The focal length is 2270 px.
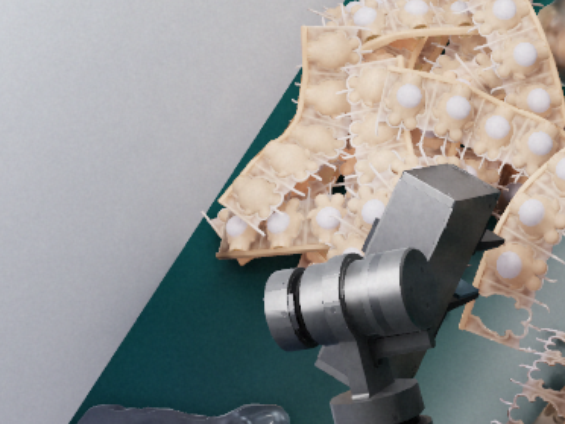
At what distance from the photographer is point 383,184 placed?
5.972ft

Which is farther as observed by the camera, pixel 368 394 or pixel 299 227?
pixel 299 227

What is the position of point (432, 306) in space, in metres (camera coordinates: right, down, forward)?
(0.091, 0.057, 1.385)

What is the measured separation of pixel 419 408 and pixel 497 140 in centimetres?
51.1

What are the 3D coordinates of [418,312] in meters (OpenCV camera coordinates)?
(0.082, 0.060, 1.366)

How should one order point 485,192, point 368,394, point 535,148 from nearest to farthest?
point 368,394 < point 485,192 < point 535,148

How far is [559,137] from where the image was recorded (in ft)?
6.083

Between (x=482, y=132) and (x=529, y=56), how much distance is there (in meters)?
0.074

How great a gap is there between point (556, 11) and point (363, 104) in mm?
190

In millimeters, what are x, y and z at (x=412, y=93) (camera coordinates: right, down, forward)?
(105, -96, 1843)

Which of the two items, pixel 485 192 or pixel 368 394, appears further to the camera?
pixel 485 192

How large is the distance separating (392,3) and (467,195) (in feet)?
1.422

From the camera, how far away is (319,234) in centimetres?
184.3

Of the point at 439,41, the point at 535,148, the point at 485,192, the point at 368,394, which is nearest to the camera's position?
the point at 368,394

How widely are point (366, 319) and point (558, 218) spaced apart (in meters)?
0.334

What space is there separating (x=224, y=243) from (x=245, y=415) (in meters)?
0.154

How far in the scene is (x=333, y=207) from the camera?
1846 millimetres

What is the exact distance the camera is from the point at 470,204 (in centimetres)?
152.9

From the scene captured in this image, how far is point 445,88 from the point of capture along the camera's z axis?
1861mm

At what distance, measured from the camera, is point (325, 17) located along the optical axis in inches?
76.60

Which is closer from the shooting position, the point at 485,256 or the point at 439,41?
the point at 485,256

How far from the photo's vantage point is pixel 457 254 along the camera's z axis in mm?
1562

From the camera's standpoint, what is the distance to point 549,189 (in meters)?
1.679
